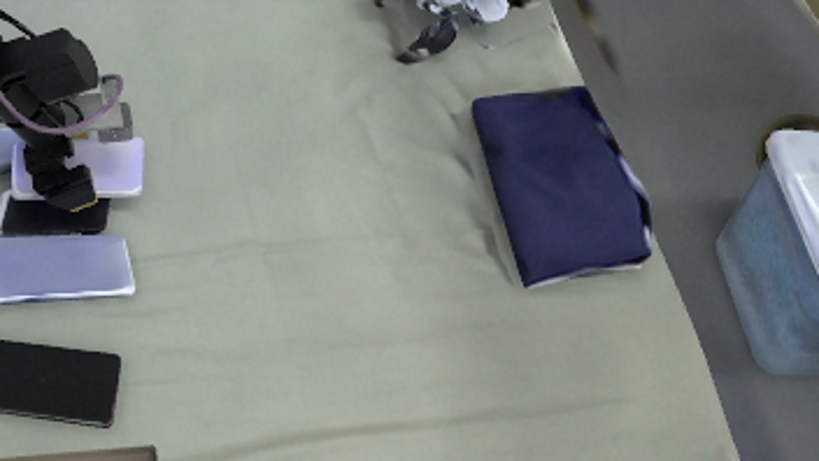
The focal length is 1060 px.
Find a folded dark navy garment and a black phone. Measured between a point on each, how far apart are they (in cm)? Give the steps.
Folded dark navy garment: pixel (552, 208), depth ≈ 145.6 cm
Black phone: pixel (75, 376), depth ≈ 121.5 cm
Gap in the image plane ≈ 62.5 cm
Depth gap = 145.6 − 121.5 = 24.1 cm
Distance = √(gap in the image plane² + depth gap²) = √(62.5² + 24.1²) = 67.0 cm
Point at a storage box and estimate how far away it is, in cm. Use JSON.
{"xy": [775, 254], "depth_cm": 196.0}
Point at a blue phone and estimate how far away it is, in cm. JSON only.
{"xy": [19, 273], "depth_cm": 126.7}
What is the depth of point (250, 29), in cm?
157.6
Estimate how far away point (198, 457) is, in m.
1.201
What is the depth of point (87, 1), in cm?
153.4
